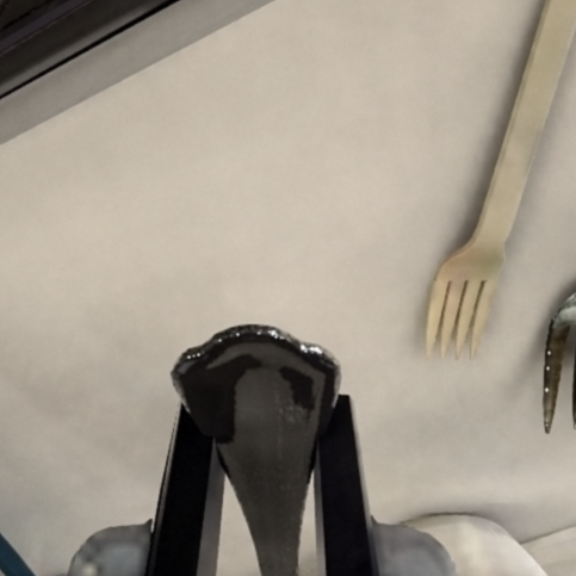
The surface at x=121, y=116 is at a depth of 184 mm.
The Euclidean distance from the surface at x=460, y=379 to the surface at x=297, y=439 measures 194 mm.
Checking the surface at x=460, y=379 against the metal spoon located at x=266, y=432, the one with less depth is the metal spoon located at x=266, y=432.
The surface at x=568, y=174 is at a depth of 210 mm.
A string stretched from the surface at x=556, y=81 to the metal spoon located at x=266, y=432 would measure 141 mm.
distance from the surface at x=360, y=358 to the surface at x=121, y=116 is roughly 138 mm
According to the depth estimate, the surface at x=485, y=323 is 255 mm from the camera.
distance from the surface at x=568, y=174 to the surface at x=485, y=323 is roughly 70 mm
